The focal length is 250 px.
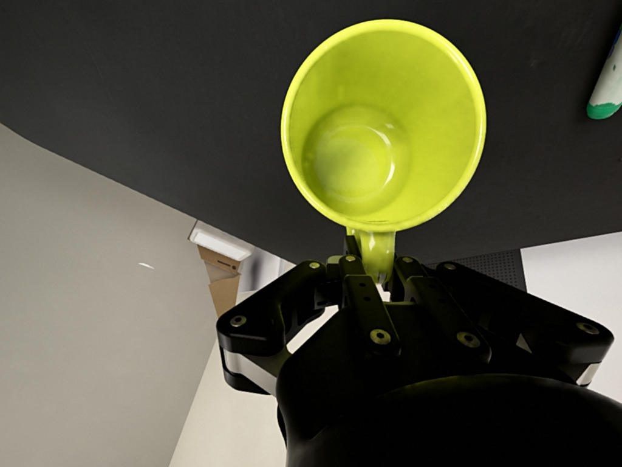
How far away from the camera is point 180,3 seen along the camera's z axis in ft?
0.61

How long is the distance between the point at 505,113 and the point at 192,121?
307 mm

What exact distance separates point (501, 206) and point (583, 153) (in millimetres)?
87

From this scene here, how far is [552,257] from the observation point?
0.64 m

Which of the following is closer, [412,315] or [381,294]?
[412,315]

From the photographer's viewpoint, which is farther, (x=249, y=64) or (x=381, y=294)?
(x=381, y=294)

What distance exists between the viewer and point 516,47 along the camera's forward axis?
16.6 cm

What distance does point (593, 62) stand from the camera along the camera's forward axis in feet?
0.54

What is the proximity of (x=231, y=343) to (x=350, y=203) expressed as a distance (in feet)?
0.45

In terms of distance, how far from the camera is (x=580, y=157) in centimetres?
22.2

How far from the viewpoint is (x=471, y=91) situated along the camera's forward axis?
0.10m

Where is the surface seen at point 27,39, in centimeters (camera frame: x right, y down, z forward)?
(-27.4, -18.7, 24.4)

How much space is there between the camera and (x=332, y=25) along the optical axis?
0.18 meters

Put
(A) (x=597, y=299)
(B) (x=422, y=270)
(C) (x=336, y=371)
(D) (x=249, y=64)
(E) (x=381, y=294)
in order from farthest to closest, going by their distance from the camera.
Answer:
(E) (x=381, y=294) → (A) (x=597, y=299) → (D) (x=249, y=64) → (B) (x=422, y=270) → (C) (x=336, y=371)

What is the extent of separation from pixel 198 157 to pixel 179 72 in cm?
12.2

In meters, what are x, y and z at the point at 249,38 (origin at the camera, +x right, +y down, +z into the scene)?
(-0.048, -0.152, 0.198)

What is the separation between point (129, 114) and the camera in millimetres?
303
